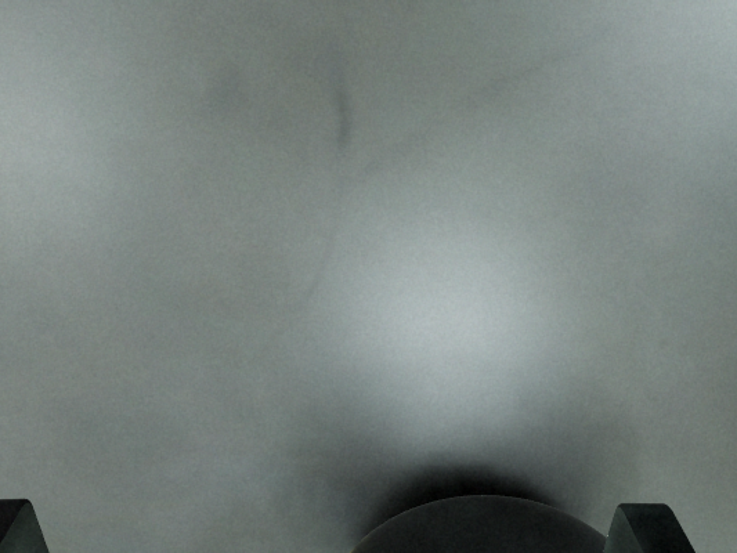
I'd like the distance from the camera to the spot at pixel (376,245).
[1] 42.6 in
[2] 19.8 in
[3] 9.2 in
3
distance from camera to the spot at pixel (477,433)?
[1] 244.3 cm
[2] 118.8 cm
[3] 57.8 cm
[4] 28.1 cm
4
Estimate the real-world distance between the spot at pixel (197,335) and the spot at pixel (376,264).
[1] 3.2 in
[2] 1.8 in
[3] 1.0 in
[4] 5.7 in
1
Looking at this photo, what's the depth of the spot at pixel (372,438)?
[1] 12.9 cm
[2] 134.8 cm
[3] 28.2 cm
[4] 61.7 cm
3
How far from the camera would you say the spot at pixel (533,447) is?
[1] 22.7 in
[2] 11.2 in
2
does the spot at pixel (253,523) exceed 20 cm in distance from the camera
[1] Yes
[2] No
1
